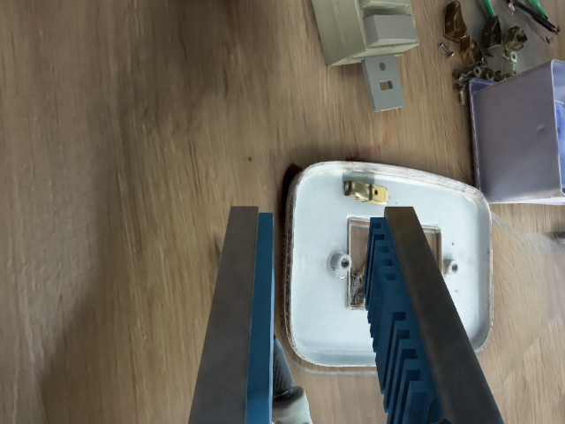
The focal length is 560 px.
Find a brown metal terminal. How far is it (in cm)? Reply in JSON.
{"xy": [460, 29], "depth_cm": 30.5}
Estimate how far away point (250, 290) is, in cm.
9.3
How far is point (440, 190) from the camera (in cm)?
28.8
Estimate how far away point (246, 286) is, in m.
0.093
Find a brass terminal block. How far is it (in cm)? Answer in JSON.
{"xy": [366, 190], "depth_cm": 25.2}
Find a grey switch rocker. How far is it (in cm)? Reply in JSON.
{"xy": [382, 35], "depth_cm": 22.8}
